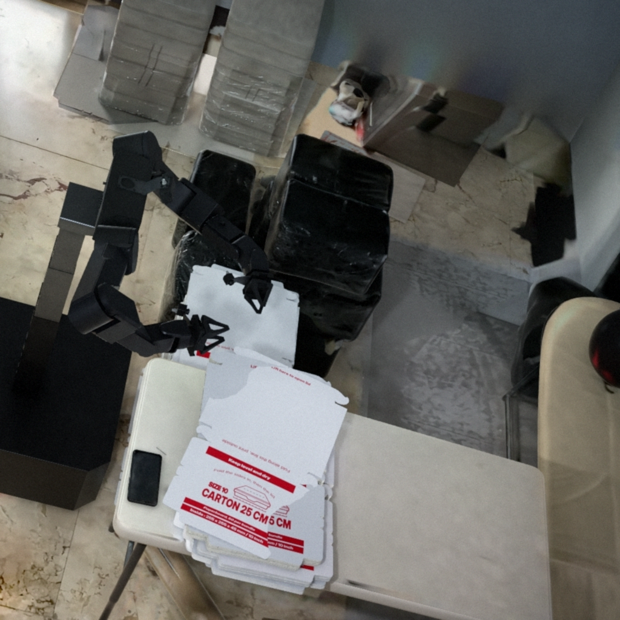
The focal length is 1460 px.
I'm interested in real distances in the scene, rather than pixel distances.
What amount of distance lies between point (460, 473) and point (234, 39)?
2240mm

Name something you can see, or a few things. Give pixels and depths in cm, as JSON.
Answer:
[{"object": "wrapped pack", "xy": [321, 233], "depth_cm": 482.0}]

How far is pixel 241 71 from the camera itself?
5789 mm

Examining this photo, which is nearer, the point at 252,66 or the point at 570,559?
the point at 570,559

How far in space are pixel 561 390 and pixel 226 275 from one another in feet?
4.568

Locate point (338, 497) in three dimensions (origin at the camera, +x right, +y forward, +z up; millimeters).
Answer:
(77, 4001, -513)

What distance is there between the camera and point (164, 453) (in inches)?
153.65

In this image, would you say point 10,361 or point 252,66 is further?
point 252,66

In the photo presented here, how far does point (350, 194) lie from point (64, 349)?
1128 millimetres

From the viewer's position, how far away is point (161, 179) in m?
3.985

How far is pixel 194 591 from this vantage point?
441.2 cm

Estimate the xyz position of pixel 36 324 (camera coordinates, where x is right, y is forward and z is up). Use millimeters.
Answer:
(-805, 4292, -42)

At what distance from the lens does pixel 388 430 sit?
4.230 metres

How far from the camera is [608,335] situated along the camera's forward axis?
16.639 ft

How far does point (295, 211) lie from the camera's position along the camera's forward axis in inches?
191.27

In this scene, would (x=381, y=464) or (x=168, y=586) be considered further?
(x=168, y=586)

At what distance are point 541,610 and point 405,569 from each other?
0.397 m

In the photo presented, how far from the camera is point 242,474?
3840mm
